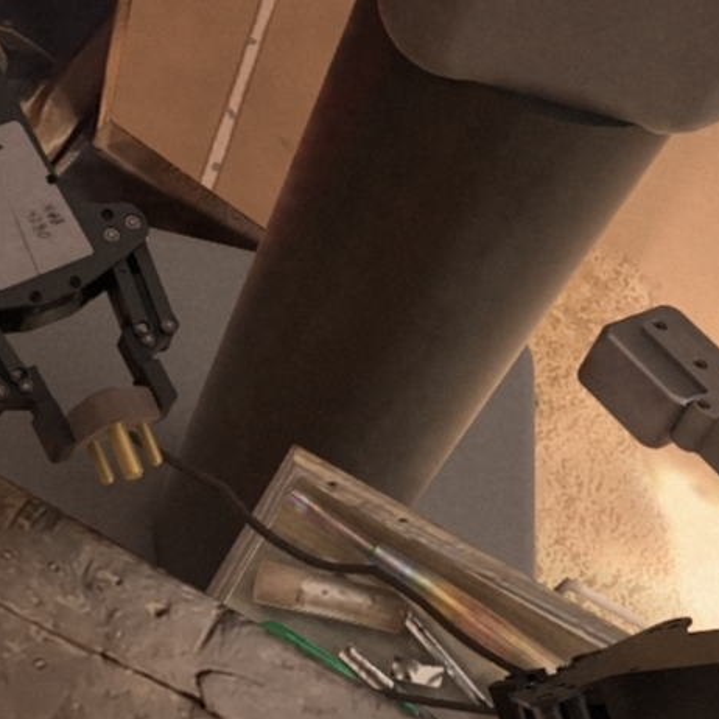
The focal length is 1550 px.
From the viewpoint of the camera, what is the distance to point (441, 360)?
2.809 ft

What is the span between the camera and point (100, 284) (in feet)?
1.974

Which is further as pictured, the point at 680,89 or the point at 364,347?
the point at 364,347

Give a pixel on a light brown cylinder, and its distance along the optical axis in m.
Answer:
(347,598), 0.706 m

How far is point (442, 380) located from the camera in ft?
2.873

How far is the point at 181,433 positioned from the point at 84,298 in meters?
0.648

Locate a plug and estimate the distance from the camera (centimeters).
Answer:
(100, 416), 54.0 centimeters

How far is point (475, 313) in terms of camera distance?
82.1 centimetres

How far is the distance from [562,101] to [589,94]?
14 millimetres

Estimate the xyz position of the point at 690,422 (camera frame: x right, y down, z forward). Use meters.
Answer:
(0.109, 0.021, 0.516)

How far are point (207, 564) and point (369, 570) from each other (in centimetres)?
49.2

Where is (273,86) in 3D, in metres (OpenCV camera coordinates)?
(-0.091, -0.284, 1.653)

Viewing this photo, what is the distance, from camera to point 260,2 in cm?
171.5

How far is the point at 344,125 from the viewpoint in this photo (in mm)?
779

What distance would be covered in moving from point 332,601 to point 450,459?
60.9cm

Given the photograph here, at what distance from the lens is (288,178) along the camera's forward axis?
86.7 centimetres

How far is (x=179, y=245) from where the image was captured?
4.412ft
